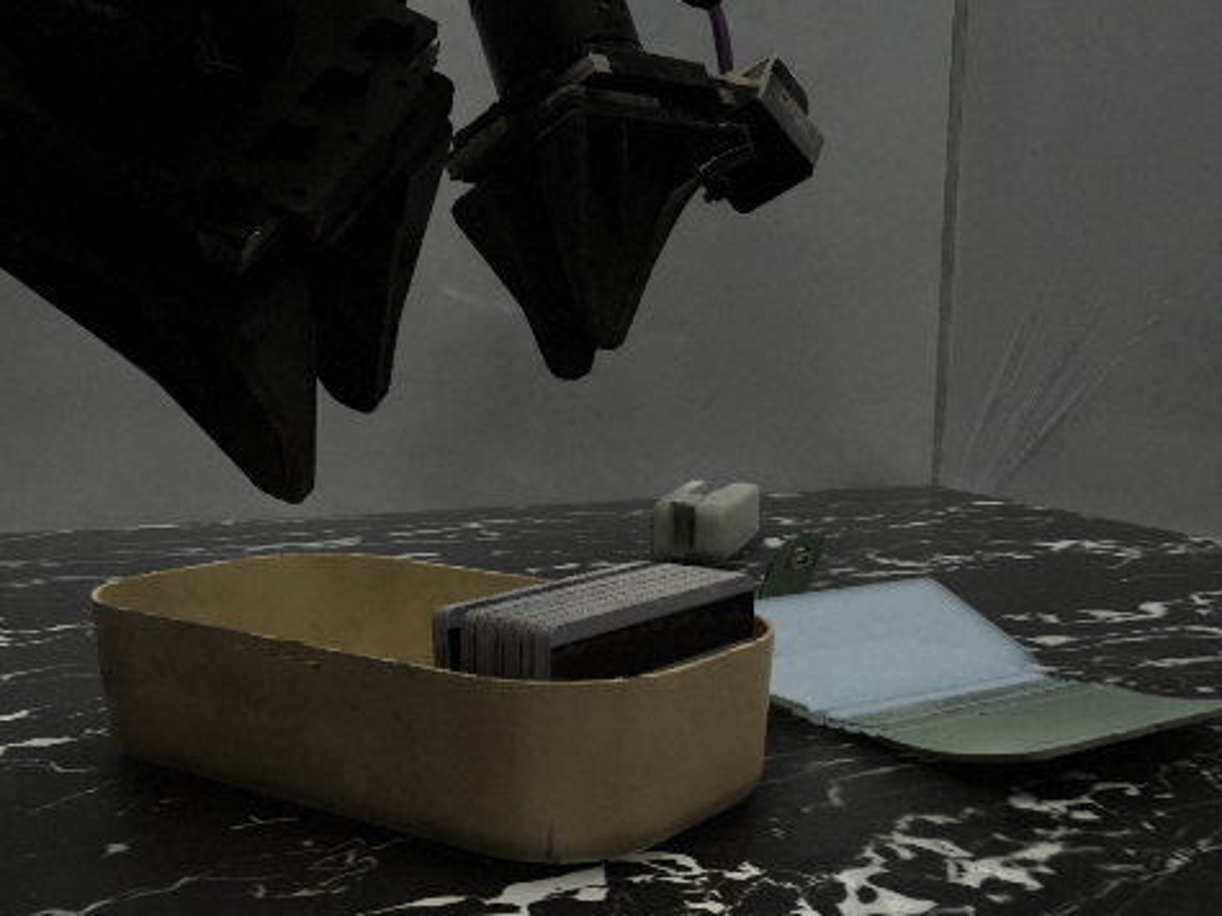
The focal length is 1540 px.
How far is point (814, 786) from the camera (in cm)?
40.8
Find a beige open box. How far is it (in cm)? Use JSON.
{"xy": [683, 744], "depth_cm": 35.2}
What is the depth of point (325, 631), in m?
0.492
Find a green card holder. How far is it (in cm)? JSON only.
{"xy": [989, 698], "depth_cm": 48.7}
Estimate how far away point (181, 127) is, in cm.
28.8
